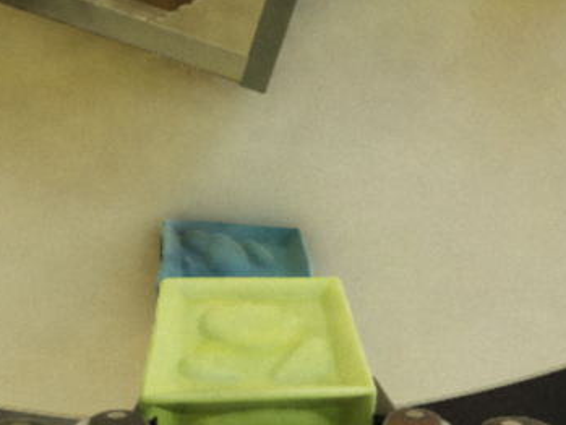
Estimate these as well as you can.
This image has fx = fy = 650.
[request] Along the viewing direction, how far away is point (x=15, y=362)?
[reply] 28.4 cm.
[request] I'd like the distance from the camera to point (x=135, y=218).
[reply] 26.4 cm.
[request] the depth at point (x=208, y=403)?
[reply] 14.2 cm.
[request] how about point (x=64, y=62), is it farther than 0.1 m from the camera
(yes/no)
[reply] Yes.
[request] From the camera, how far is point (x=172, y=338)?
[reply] 16.6 cm.
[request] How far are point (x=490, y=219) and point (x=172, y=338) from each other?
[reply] 16.1 cm.
